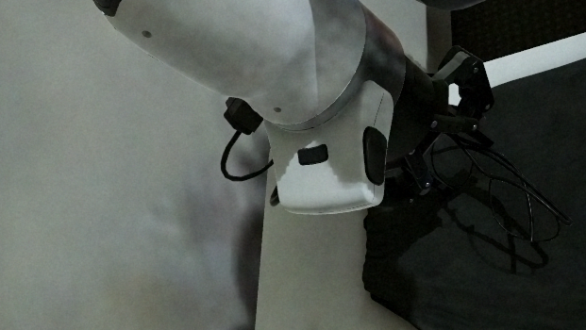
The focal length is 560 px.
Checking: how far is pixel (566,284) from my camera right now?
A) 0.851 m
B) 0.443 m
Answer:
B
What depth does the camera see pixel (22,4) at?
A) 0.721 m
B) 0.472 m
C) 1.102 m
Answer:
A
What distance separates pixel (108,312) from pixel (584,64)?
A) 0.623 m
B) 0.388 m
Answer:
A
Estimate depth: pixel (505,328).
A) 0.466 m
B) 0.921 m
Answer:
A
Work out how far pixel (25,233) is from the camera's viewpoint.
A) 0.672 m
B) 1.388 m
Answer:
A
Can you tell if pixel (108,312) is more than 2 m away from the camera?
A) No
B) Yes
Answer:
A
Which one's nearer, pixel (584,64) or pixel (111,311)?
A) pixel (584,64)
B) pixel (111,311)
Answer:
A
